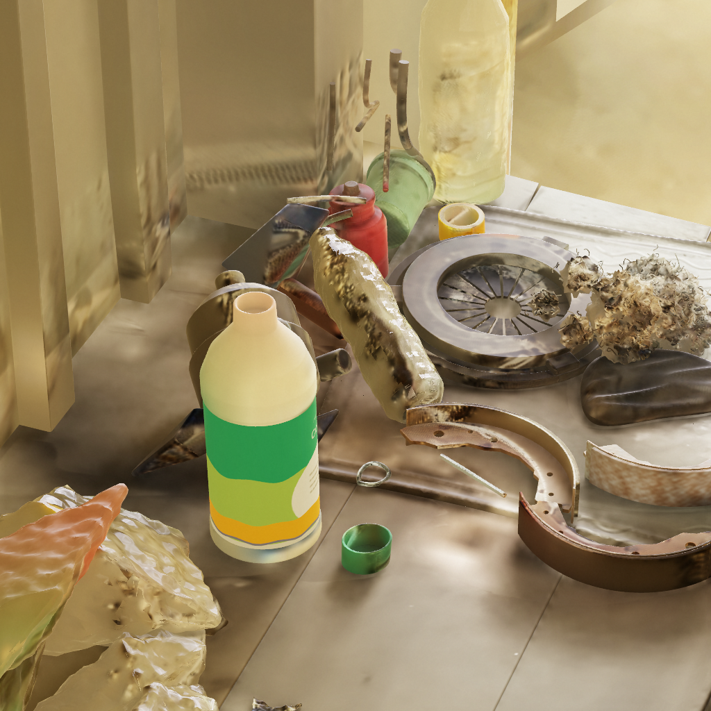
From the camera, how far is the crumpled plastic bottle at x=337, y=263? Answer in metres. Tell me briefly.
Around 2.48 m.
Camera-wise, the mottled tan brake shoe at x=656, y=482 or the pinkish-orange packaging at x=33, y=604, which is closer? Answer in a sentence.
The pinkish-orange packaging is closest.
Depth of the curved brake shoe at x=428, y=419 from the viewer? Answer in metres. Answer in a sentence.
It's 2.40 m away.
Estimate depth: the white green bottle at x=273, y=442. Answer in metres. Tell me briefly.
2.20 m, roughly.
